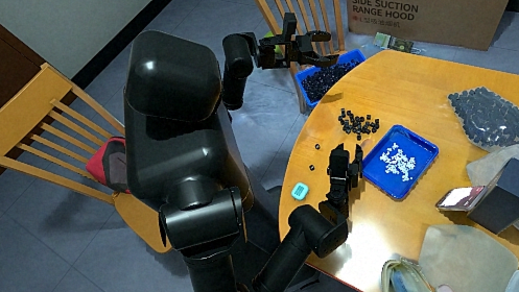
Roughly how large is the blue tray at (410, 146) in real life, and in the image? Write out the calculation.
Physical size ≈ 16.2 cm
Opposite edges: (378, 143), (419, 176)
Size in the image = √((419 - 378)² + (176 - 143)²) = 53 px
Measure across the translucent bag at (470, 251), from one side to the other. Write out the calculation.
Physical size ≈ 17.0 cm
Opposite edges: (453, 289), (481, 230)
Size in the image = √((481 - 453)² + (289 - 230)²) = 65 px
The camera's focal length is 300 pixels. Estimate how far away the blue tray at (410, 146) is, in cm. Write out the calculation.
Distance from the camera = focal length × physical size / size in the image = 300 × 16.2 / 53 = 91.7 cm
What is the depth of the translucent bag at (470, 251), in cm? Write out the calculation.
Distance from the camera = focal length × physical size / size in the image = 300 × 17.0 / 65 = 78.5 cm
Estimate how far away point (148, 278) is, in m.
1.677
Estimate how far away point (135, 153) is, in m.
0.575
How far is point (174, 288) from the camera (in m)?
1.624
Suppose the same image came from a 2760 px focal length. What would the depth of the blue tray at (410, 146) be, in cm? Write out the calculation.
Distance from the camera = focal length × physical size / size in the image = 2760 × 16.2 / 53 = 843.6 cm
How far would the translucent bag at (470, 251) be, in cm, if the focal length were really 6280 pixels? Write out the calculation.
Distance from the camera = focal length × physical size / size in the image = 6280 × 17.0 / 65 = 1642.5 cm
